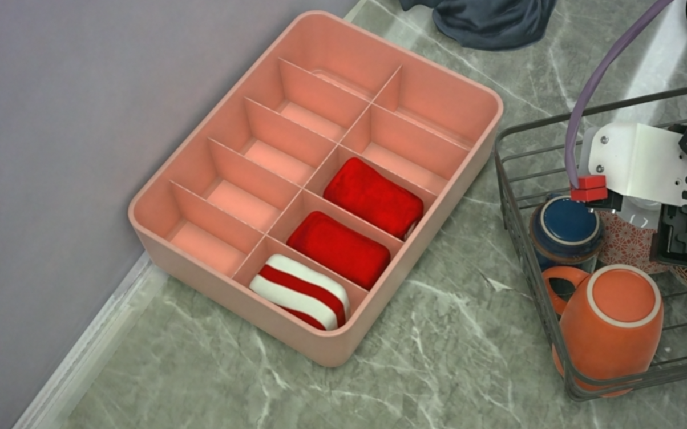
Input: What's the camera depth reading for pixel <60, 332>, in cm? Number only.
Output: 88.7
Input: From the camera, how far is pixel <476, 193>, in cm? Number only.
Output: 98.6
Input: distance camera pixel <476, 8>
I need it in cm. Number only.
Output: 107.7
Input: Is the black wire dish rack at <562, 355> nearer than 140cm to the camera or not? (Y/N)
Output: Y.
